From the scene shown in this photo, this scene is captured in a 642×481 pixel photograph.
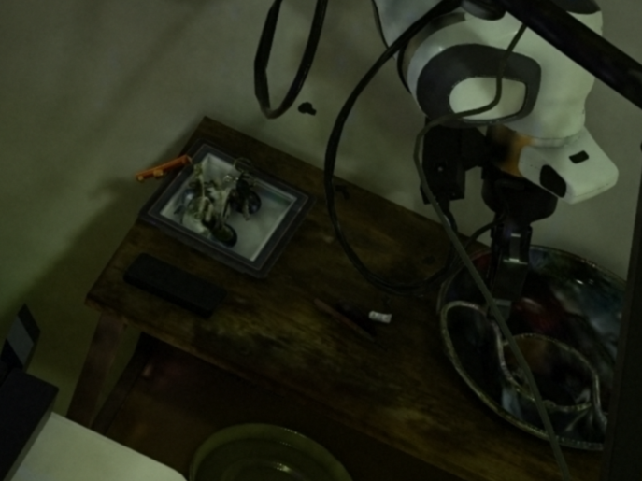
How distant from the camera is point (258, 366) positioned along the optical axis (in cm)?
165.3

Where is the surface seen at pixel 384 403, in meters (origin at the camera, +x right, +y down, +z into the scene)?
(0.062, 0.158, 1.672)

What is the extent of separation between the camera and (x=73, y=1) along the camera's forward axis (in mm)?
1897

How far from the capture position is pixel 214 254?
5.629 ft

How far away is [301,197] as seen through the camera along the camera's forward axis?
6.007 feet

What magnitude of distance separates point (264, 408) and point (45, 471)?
75.6 cm

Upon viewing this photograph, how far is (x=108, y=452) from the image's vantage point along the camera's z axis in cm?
139.2

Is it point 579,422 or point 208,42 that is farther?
point 208,42

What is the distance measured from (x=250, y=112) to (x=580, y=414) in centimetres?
50.6

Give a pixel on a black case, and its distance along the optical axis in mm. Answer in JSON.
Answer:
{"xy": [147, 275], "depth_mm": 1676}

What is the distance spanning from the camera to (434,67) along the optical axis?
4.922 feet

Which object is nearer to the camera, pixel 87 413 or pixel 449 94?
pixel 449 94

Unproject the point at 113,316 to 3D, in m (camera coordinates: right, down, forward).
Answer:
(-0.198, 0.072, 1.658)

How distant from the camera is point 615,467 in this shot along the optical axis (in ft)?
3.154

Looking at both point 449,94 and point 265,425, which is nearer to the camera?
point 449,94

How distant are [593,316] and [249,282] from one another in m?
0.386

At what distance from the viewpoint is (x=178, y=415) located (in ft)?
6.704

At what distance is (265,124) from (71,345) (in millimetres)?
450
